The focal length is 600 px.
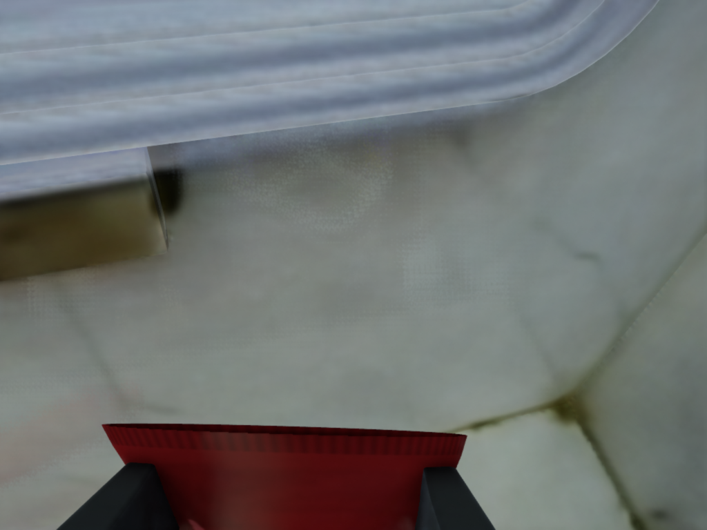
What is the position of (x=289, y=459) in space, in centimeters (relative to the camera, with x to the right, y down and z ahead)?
(-0.9, 2.7, 8.4)

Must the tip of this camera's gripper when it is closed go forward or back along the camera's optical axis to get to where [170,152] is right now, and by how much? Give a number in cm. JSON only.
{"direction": "forward", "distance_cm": 6.0}

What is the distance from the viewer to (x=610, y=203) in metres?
0.240

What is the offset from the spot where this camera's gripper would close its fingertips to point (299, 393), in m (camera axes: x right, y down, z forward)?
(-0.017, 0.030, 0.194)

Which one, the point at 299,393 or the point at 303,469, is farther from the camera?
the point at 299,393

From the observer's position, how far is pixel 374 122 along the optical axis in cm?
17.1

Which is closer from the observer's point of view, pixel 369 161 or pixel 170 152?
pixel 170 152

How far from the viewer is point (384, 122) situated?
0.172 metres

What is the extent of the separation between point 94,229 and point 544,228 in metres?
0.167

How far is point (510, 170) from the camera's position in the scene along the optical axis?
206 millimetres

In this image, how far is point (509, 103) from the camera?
18.1 centimetres

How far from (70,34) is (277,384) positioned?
7.73 inches

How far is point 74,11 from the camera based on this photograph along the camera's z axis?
0.106 meters

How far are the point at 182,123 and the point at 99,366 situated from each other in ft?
0.428

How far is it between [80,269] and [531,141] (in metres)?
0.149

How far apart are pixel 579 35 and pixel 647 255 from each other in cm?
17.0

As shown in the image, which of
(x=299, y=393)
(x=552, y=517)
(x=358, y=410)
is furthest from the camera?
(x=552, y=517)

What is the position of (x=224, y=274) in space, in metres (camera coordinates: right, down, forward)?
(-0.044, 0.003, 0.205)

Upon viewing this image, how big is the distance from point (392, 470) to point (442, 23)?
0.317 feet

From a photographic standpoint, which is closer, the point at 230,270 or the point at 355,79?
the point at 355,79

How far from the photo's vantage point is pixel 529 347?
0.331 metres

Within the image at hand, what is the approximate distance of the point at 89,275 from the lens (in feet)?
0.611

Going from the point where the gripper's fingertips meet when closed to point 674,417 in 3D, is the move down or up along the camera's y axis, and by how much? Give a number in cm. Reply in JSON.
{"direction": "down", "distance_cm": 5.1}

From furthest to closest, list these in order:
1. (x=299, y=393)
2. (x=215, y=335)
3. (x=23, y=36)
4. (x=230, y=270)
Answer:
(x=299, y=393), (x=215, y=335), (x=230, y=270), (x=23, y=36)

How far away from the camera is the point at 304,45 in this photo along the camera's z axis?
126 mm

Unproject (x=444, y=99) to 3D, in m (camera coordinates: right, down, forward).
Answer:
(0.023, -0.041, 0.149)

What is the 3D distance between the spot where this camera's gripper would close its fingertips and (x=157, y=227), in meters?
0.086
